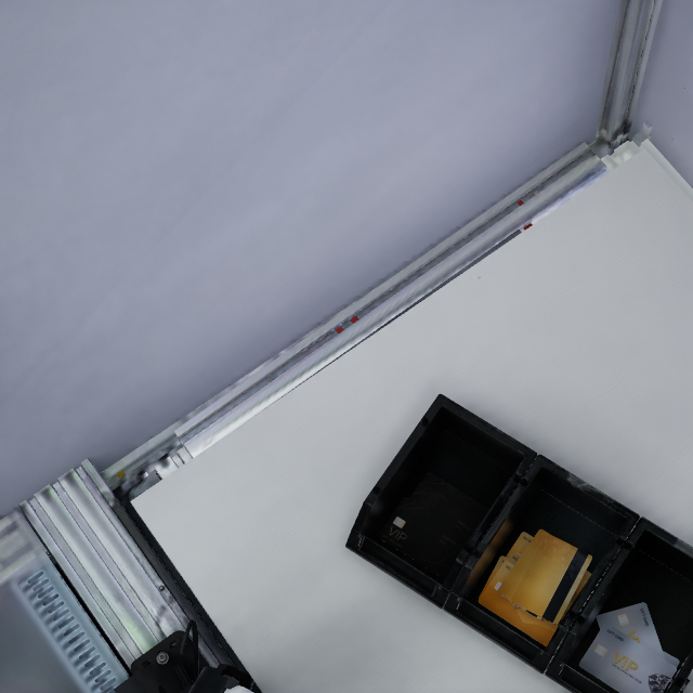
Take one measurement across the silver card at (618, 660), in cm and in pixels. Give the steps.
True size ≈ 8.4 cm
Edge pixels: (592, 644), (663, 689)
Apparent size = √((663 − 592)² + (689 − 644)²) = 84 px
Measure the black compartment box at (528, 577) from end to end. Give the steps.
True size ≈ 18.7 cm
Edge pixels: (490, 640), (587, 483)
Apparent size = √((587 − 490)² + (640 − 483)²) = 185 px
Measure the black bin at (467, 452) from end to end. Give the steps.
True size ≈ 18.7 cm
Edge pixels: (390, 575), (486, 421)
Apparent size = √((486 − 390)² + (575 − 421)²) = 181 px
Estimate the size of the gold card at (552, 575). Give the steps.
True size ≈ 8.4 cm
Edge pixels: (533, 613), (569, 544)
Apparent size = √((569 − 533)² + (613 − 544)²) = 78 px
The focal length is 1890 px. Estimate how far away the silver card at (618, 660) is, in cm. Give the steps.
Depth = focal length × true size / apparent size = 1890 × 8.4 / 84 = 189.0 cm
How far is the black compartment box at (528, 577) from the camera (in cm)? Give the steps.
Depth = focal length × true size / apparent size = 1890 × 18.7 / 185 = 191.0 cm
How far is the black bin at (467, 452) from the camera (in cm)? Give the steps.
Depth = focal length × true size / apparent size = 1890 × 18.7 / 181 = 195.3 cm
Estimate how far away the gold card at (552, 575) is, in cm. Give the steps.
Depth = focal length × true size / apparent size = 1890 × 8.4 / 78 = 203.5 cm
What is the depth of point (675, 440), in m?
2.01
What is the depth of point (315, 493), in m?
2.01
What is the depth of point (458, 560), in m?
1.89
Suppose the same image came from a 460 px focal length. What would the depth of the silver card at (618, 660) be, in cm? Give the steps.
Depth = focal length × true size / apparent size = 460 × 8.4 / 84 = 46.0 cm
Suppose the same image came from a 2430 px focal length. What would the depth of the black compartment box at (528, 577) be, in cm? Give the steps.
Depth = focal length × true size / apparent size = 2430 × 18.7 / 185 = 245.6 cm
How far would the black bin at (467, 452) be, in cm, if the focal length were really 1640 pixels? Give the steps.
Depth = focal length × true size / apparent size = 1640 × 18.7 / 181 = 169.4 cm
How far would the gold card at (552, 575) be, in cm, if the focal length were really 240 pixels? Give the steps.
Depth = focal length × true size / apparent size = 240 × 8.4 / 78 = 25.8 cm
